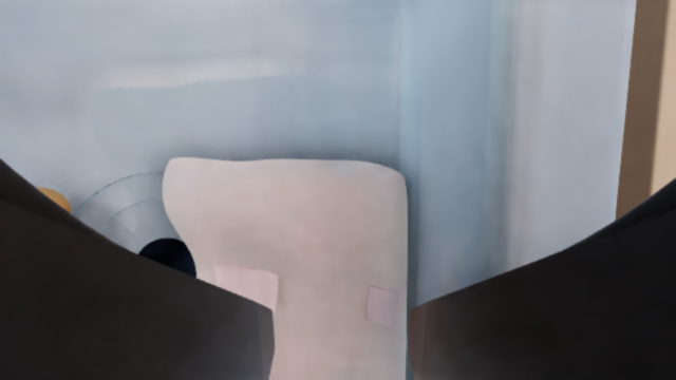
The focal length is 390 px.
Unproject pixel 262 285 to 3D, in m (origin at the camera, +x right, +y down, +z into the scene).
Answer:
(-0.021, 0.027, 0.111)

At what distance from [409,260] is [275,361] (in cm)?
5.0

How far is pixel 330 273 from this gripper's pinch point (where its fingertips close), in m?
0.020

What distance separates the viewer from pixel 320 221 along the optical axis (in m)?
0.108

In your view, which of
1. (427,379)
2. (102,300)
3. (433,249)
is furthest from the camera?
(433,249)

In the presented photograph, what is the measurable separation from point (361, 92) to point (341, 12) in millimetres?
24

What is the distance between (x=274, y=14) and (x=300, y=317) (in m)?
0.088

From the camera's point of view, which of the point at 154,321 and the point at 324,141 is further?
the point at 324,141

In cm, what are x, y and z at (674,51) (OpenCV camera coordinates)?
(17.3, -7.1, 20.2)

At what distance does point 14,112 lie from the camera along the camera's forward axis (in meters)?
0.108

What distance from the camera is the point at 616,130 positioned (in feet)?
0.251

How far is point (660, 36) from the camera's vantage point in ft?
0.667

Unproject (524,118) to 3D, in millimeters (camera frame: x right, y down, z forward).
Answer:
(35, -13, 74)

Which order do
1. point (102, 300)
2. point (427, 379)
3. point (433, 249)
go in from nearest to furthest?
point (102, 300) → point (427, 379) → point (433, 249)

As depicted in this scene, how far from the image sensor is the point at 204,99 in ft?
0.379

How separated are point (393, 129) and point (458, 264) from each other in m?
0.051

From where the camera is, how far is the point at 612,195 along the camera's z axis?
79 millimetres

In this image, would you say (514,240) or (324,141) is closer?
(514,240)

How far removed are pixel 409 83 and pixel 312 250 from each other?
0.191 feet

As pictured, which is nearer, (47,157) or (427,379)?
(427,379)

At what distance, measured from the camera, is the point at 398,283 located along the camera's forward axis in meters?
0.119

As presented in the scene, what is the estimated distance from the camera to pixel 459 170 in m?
0.091

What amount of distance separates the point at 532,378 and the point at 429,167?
2.93 inches

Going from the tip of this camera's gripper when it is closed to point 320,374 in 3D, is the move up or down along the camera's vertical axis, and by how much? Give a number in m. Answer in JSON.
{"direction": "down", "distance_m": 0.021}

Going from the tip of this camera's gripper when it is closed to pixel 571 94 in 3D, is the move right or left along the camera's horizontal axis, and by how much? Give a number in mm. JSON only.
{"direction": "right", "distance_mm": 43}

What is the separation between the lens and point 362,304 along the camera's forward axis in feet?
0.381

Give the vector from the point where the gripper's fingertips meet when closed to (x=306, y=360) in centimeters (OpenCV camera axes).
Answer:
(-1.0, 1.6, 1.9)
